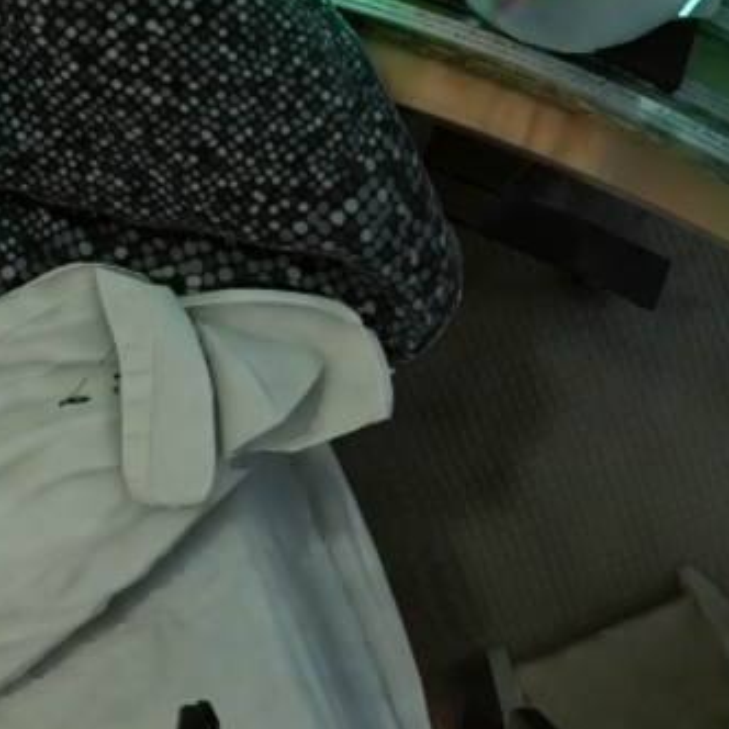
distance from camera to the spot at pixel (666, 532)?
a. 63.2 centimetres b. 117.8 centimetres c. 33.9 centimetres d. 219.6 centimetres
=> b. 117.8 centimetres
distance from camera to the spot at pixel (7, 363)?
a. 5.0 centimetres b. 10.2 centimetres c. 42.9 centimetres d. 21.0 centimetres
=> c. 42.9 centimetres
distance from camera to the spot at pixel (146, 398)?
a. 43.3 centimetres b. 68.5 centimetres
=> a. 43.3 centimetres
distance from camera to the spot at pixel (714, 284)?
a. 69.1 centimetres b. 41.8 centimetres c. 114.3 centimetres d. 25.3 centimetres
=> c. 114.3 centimetres
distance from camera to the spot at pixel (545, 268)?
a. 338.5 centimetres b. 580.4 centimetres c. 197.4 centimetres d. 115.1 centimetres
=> d. 115.1 centimetres
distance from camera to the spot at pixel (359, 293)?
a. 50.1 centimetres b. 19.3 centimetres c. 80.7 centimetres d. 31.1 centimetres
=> a. 50.1 centimetres
